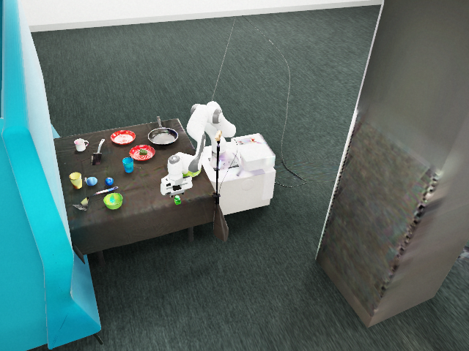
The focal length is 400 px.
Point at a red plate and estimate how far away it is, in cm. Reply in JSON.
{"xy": [149, 148], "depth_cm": 305.4}
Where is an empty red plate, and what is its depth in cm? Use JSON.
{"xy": [125, 140], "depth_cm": 314.1}
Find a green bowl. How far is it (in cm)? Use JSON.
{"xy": [111, 201], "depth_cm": 259.9}
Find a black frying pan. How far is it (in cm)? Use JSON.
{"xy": [166, 134], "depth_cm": 321.8}
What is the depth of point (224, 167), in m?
3.15
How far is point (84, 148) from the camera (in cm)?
301.8
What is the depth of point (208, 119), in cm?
263.6
